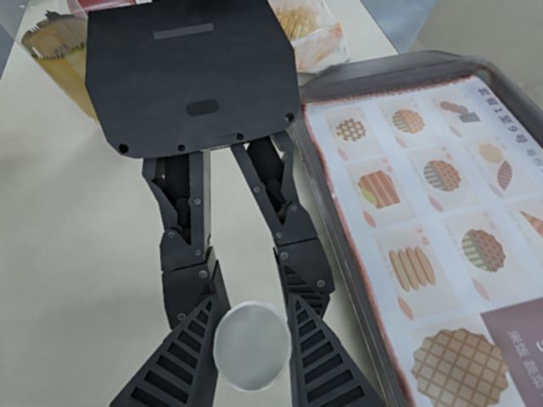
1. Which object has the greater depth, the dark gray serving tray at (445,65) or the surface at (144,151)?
the dark gray serving tray at (445,65)
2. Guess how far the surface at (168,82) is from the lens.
around 9.2 cm
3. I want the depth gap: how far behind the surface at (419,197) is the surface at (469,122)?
around 4.6 cm
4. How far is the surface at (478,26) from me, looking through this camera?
around 47.6 cm
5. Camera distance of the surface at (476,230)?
around 23.6 cm
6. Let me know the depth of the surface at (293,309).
around 9.5 cm
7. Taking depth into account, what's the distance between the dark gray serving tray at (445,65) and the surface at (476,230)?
around 23.4 cm
